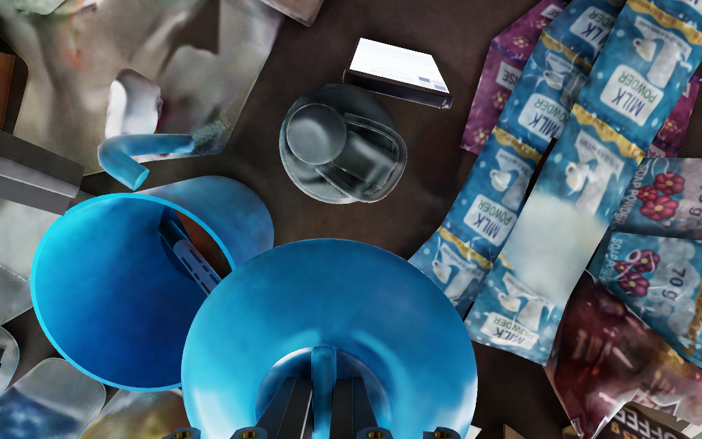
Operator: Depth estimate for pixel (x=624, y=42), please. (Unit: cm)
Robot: That's 36.0 cm.
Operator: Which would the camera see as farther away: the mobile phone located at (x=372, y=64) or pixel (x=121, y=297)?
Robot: That's pixel (x=121, y=297).
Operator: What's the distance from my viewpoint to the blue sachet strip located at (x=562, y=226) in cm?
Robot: 36.6 cm, roughly.
